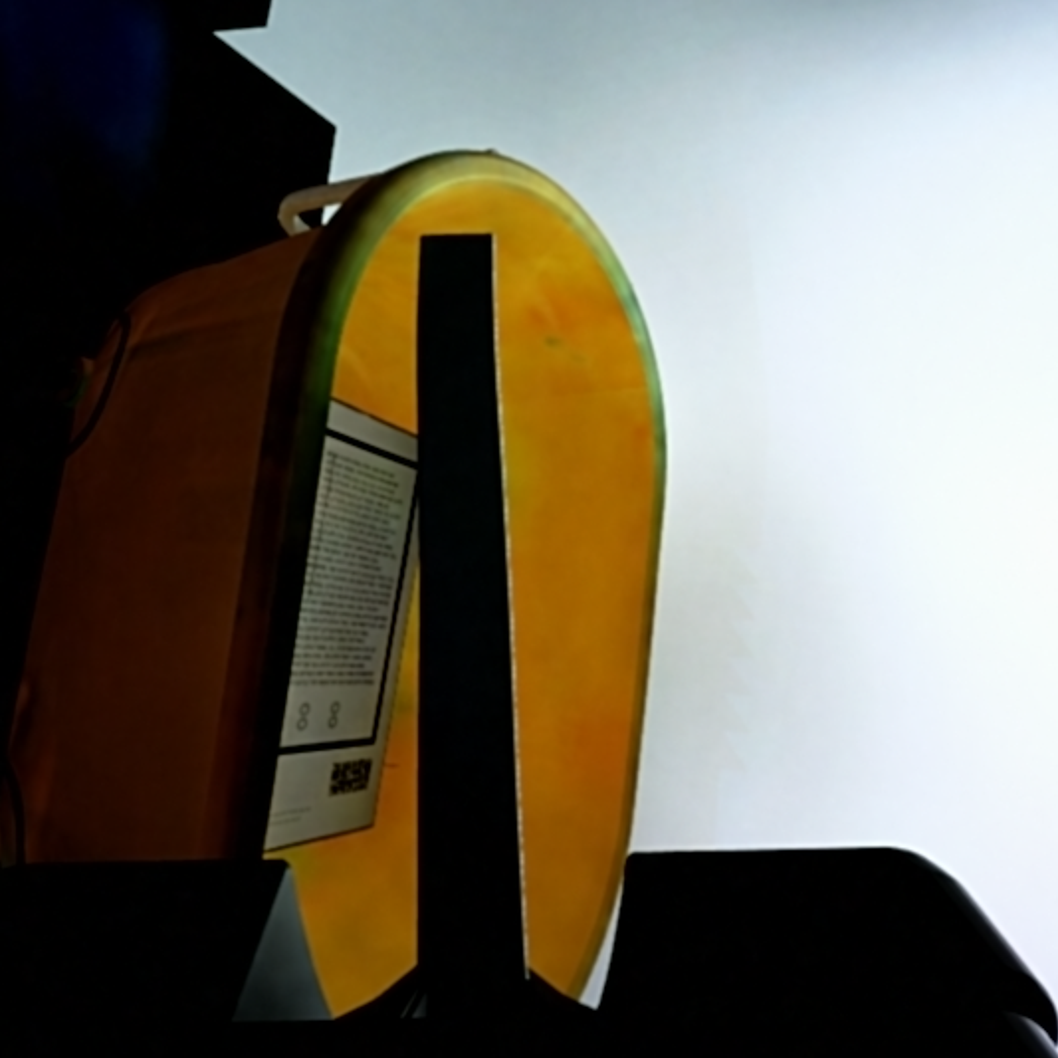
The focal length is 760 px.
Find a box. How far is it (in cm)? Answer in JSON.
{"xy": [476, 973], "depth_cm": 11.8}
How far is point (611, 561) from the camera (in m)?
0.331
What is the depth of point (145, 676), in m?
0.186
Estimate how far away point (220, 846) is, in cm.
15.0
